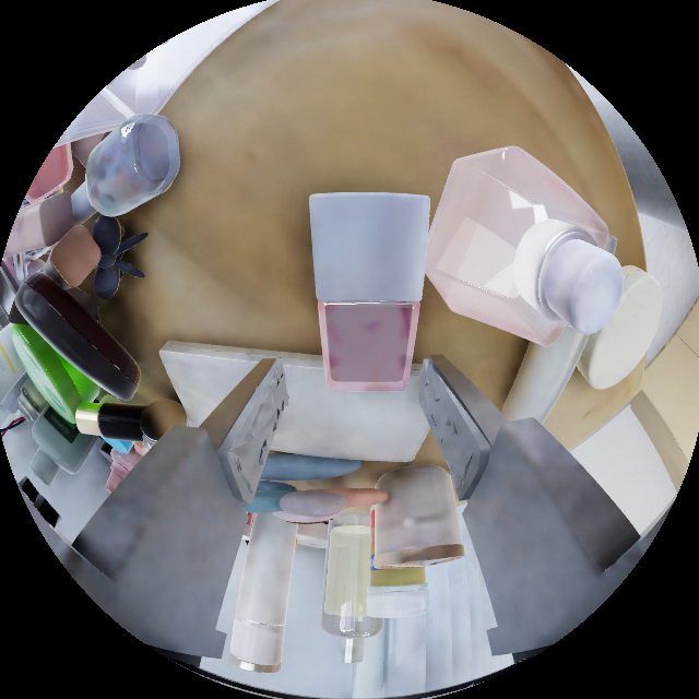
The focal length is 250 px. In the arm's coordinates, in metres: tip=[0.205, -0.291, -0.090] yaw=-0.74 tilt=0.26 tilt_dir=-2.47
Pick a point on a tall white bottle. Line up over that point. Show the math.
Tall white bottle: at (280, 548)
Going straight down, the gripper lands at: (353, 371)
Gap right in the image ~ -0.067 m
Gap up in the image ~ -0.185 m
Image right, in the arm's axes = (cos(yaw), sin(yaw)) = (cos(-0.74), sin(-0.74)) = (0.738, -0.674)
Image up, in the arm's axes = (-sin(yaw), cos(yaw)) = (0.674, 0.738)
Move = gap right * image right + gap up * image up = -0.067 * (0.738, -0.674) + (-0.185) * (0.674, 0.738) = (-0.174, -0.091) m
Target = tip + move = (0.205, -0.291) + (-0.174, -0.091) = (0.031, -0.382) m
Length of the move = sqrt((-0.174)**2 + (-0.091)**2) = 0.196 m
Lined up already (within 0.02 m)? 0.196 >= 0.02, so no
